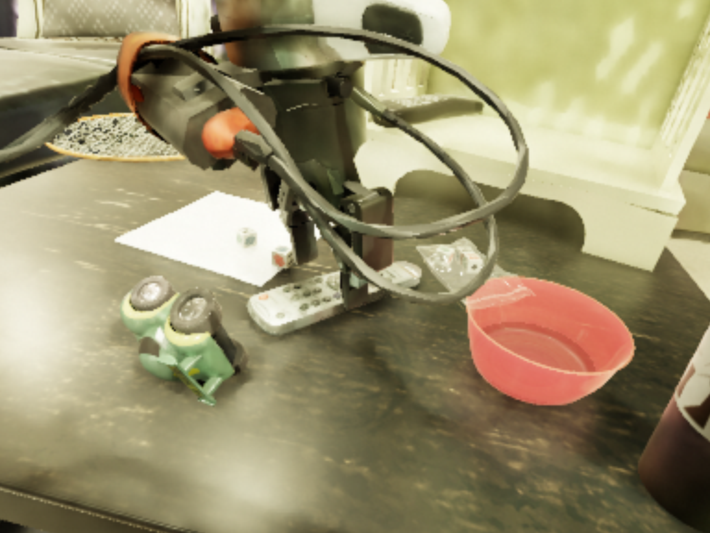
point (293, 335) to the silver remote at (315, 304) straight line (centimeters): 3.1
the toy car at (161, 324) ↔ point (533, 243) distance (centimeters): 43.8
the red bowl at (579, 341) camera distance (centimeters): 36.1
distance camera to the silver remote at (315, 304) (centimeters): 36.8
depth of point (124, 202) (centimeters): 54.7
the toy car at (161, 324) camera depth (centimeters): 28.4
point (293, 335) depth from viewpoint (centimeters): 35.9
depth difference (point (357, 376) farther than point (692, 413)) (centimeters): 9.9
